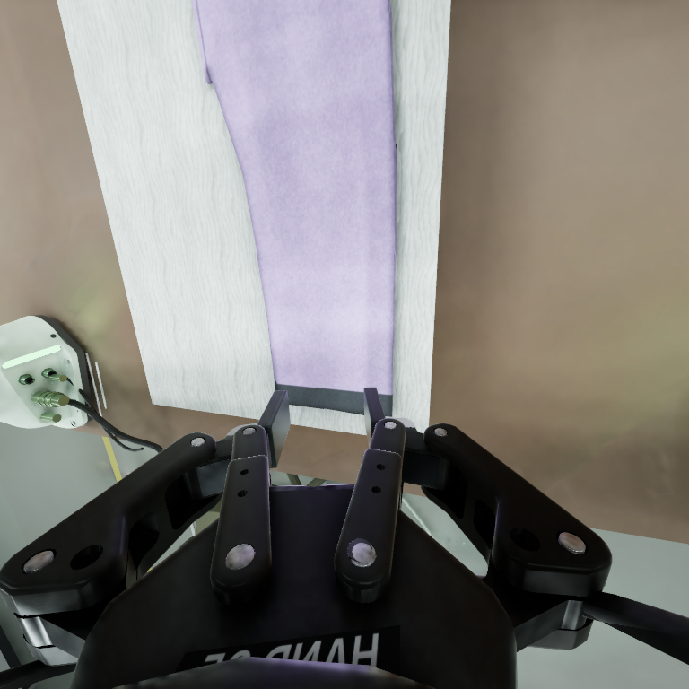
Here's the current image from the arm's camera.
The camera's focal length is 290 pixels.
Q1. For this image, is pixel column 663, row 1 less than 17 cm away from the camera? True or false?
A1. false

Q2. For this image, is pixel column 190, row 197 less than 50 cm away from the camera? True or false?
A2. true

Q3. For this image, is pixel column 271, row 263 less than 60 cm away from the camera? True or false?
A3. true

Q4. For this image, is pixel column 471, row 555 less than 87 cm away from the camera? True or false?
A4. false

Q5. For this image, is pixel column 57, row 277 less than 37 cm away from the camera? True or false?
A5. false

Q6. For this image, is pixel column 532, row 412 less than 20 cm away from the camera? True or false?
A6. false

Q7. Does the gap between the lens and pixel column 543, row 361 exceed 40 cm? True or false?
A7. false

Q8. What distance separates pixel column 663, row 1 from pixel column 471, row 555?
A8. 160.4 cm

